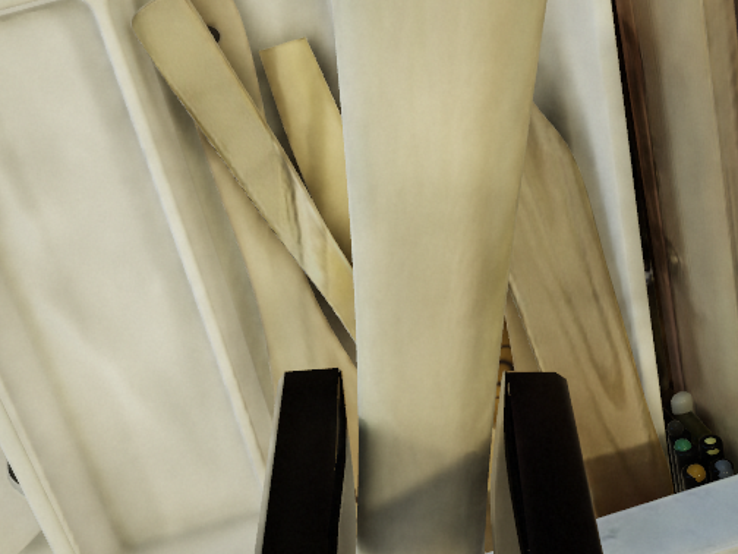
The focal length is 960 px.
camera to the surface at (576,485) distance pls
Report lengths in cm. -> around 9.0 centimeters
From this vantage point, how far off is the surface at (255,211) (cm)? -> around 41.9 centimeters
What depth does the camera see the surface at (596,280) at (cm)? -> around 43.2 centimeters
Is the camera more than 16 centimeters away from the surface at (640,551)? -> yes
